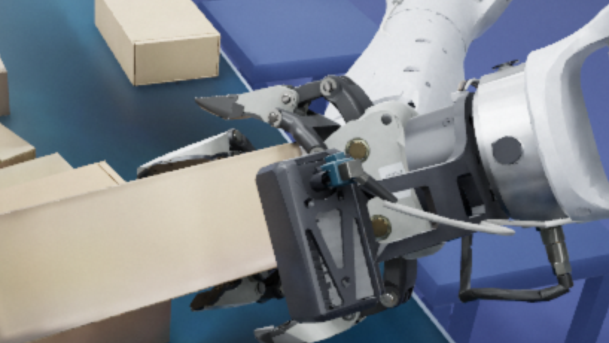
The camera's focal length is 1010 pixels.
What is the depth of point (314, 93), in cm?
51.6
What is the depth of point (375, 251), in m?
0.42
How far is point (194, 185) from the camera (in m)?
0.51
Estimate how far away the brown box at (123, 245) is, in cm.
48.9
